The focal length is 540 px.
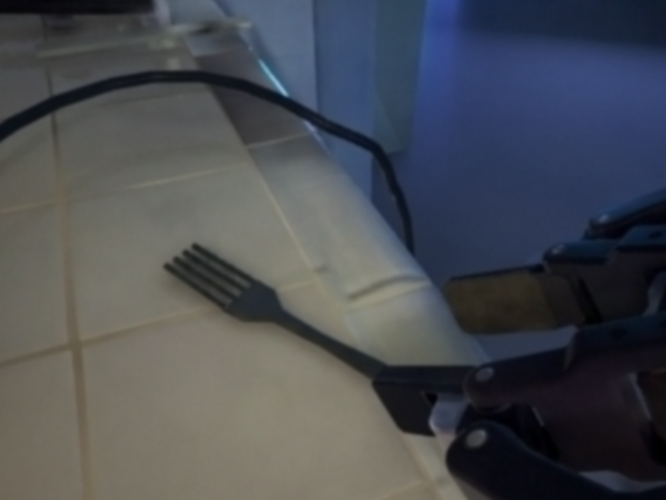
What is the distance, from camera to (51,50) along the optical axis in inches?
17.04

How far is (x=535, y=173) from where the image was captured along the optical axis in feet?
6.41

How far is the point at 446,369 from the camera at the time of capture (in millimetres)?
137

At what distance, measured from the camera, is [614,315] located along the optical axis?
14.4 cm

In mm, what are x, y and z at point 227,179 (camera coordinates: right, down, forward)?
(-61, -41, 319)

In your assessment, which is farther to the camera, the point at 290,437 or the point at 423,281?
the point at 423,281

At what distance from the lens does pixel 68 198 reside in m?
0.31

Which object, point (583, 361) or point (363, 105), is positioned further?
point (363, 105)

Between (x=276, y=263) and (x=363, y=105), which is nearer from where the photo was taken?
(x=276, y=263)

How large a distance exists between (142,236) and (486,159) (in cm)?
189.8

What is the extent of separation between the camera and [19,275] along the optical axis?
0.26m

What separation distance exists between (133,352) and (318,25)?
0.58 meters

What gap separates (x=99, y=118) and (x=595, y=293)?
0.34m

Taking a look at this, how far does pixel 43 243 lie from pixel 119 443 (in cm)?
12.8

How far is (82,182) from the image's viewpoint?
317 mm

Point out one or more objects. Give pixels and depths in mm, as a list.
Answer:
- fork (258, 298): 242 mm

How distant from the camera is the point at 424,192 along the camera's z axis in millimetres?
1861

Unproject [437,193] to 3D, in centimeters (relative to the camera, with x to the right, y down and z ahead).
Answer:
(36.6, -19.6, 185.5)
